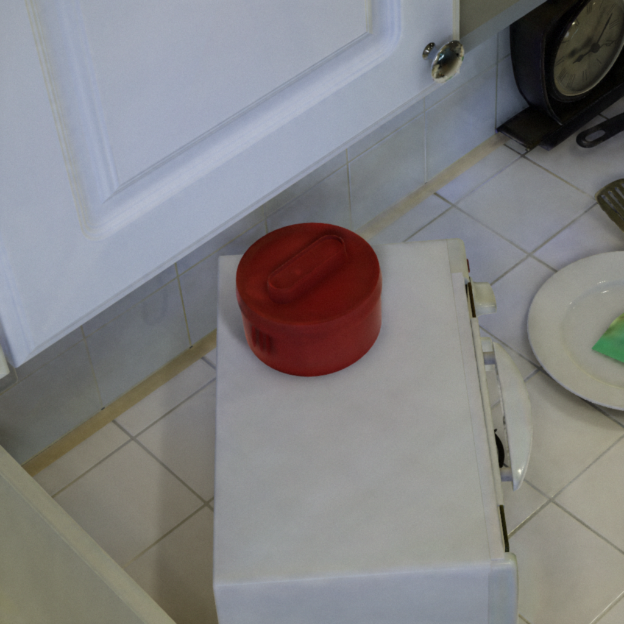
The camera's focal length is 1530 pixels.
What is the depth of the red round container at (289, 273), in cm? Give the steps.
Actual size ≈ 13.3 cm
Opposite edges: (308, 223), (308, 376)
Apparent size = 376 - 223 = 153 px
Depth = focal length × actual size / apparent size = 1530 × 13.3 / 153 = 133.0 cm
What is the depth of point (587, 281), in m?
1.551
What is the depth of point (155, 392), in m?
1.514
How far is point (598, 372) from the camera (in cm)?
148.1
